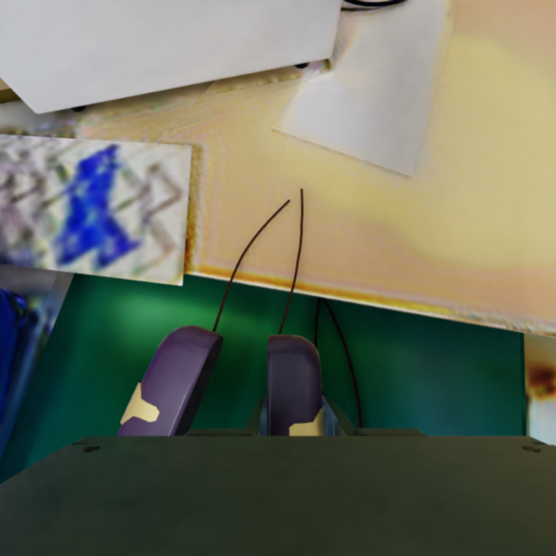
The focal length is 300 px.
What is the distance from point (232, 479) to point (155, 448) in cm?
3.2

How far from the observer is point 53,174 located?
0.245 meters

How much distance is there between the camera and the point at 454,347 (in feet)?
0.884

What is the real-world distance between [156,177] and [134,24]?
10.2 centimetres

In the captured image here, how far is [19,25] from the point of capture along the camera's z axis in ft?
0.627

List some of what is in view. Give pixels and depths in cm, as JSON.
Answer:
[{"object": "purple plastic gadget", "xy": [172, 392], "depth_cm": 16.6}]

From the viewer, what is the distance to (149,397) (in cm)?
16.6

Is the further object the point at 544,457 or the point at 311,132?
the point at 311,132

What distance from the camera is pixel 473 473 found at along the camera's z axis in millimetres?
76

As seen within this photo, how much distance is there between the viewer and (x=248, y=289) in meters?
0.281

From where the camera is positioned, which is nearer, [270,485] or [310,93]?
[270,485]

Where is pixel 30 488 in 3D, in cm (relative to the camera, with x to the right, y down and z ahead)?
(-5.8, 4.9, 6.9)

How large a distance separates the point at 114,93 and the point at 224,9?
0.112 metres

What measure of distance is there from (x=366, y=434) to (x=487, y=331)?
23.1cm

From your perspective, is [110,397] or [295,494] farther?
[110,397]

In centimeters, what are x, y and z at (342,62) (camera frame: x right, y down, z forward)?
(6.2, -20.5, 28.1)

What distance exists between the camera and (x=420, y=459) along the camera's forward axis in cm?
8.3

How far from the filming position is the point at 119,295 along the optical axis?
278mm
